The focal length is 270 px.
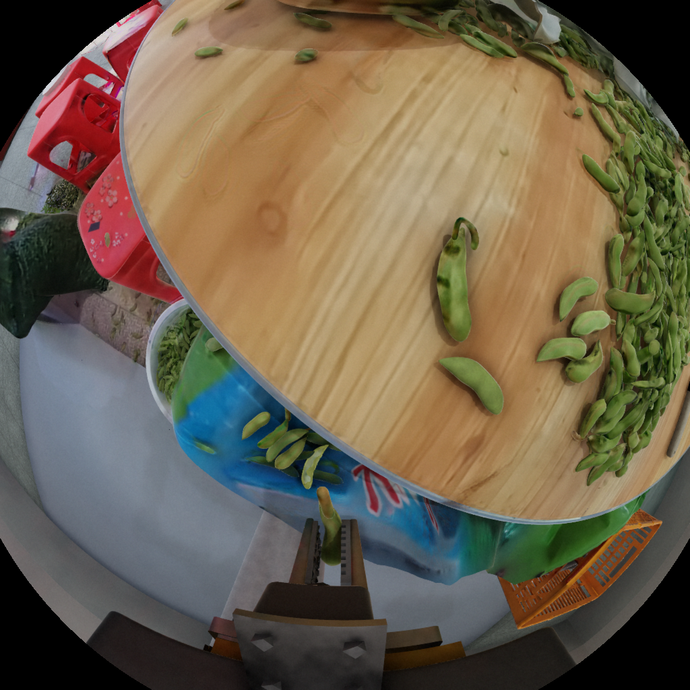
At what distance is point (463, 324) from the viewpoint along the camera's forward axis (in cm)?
11.6

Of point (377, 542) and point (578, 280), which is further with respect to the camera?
point (377, 542)

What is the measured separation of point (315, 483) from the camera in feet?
0.799

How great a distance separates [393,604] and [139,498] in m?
1.500

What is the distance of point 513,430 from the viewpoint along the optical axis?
0.436 ft

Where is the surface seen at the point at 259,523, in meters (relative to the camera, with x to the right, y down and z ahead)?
(-0.204, 0.427, 0.532)

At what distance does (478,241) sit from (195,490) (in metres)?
1.293

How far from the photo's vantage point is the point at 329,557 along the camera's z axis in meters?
0.106

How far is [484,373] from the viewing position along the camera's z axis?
12.1 centimetres

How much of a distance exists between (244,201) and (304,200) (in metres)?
0.032

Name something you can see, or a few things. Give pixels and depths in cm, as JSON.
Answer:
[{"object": "red stool", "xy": [110, 147], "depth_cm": 63.0}, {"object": "green pod", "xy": [331, 525], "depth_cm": 10.5}, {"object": "orange plastic crate", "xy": [509, 590], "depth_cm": 37.7}]

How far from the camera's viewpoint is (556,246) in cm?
12.1

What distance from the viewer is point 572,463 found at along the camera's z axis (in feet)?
0.448

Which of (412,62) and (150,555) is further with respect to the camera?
(150,555)

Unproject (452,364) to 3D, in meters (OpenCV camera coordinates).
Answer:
(0.051, 0.009, 0.122)

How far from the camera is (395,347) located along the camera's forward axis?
128mm

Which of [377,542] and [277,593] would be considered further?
[377,542]

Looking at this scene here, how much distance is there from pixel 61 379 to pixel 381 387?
1.760 metres
